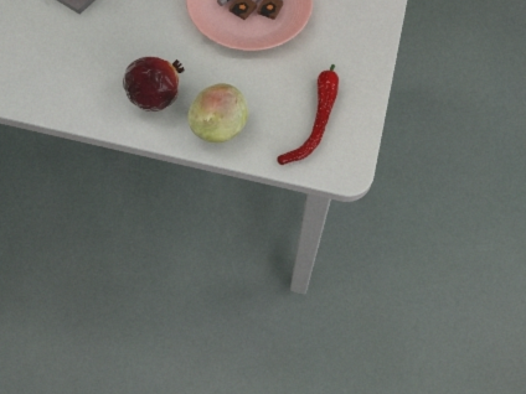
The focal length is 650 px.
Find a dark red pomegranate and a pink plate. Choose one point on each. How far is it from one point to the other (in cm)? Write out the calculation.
Dark red pomegranate: pixel (144, 79), depth ≈ 85.3 cm
Pink plate: pixel (215, 17), depth ≈ 99.8 cm
Gap across the image ≈ 12.6 cm
Depth gap = 99.8 - 85.3 = 14.5 cm
Straight-line distance = sqrt(gap across the image^2 + depth gap^2) = sqrt(12.6^2 + 14.5^2) = 19.2 cm
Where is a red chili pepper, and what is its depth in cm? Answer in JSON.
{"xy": [324, 99], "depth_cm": 92.9}
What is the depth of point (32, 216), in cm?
156.4
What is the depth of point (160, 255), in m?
1.55
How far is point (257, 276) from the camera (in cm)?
155.3
